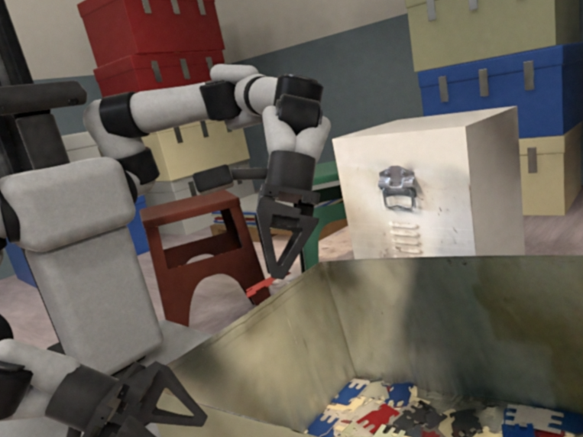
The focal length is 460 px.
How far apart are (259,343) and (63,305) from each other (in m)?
0.36

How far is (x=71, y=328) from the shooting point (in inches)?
35.08

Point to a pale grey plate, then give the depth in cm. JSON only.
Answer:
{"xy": [536, 414], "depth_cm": 80.0}

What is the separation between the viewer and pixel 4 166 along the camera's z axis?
0.93 m

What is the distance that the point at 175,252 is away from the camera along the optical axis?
64.58 inches

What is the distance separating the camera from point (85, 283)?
90.2 cm

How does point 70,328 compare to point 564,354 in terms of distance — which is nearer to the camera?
point 564,354

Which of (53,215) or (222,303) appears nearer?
(53,215)

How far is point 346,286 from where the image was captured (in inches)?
40.88

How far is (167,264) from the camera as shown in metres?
1.64

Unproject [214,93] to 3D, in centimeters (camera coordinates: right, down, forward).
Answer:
(-13.2, -21.9, 84.9)

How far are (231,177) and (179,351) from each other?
0.70 meters

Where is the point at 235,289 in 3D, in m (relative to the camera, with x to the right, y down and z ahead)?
(-0.228, 0.308, 1.981)

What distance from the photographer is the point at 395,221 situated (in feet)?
3.45

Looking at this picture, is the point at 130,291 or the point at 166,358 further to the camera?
the point at 166,358

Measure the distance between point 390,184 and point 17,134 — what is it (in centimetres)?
74.5

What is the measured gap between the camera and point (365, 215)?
1.11 m

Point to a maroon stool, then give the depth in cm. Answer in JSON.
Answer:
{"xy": [229, 257], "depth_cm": 144.1}

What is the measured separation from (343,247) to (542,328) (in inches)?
57.52
